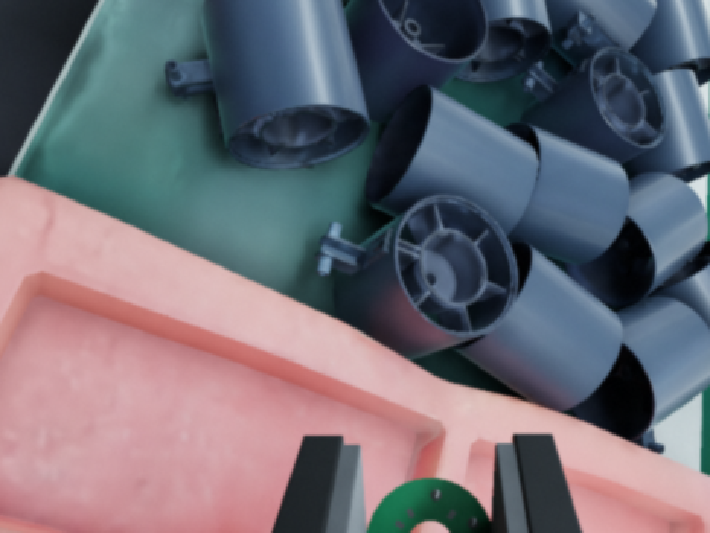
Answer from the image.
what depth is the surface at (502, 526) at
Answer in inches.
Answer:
3.7 in
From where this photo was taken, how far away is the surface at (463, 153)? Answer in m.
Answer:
0.247 m
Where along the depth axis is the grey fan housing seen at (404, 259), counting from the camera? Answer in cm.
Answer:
23.2 cm
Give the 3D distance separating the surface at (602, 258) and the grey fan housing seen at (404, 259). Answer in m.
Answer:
0.156 m
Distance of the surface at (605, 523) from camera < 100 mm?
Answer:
no
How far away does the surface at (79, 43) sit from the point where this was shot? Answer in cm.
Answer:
25.2 cm
